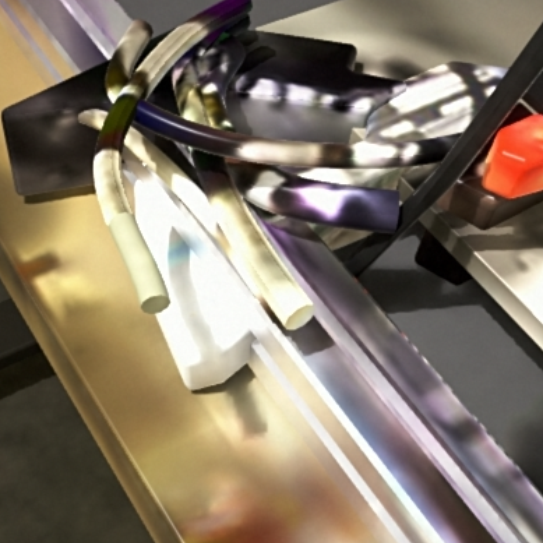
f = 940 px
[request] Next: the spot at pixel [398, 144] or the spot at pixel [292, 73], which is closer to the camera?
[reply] The spot at pixel [398, 144] is the nearer one.
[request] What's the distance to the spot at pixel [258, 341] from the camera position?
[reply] Around 35.4cm.
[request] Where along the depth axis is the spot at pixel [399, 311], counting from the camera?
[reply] Depth: 38.5cm.
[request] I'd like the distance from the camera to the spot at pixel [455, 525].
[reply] That's 28.6cm.
